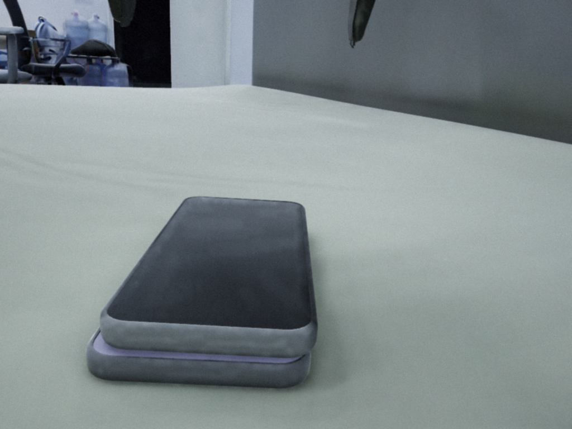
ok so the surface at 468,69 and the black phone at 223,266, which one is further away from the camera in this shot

The surface at 468,69.

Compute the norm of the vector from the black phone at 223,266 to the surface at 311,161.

Approx. 0.342 m.

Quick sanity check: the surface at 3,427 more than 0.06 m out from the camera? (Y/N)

Y.

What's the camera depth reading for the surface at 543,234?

Approx. 0.340 m.

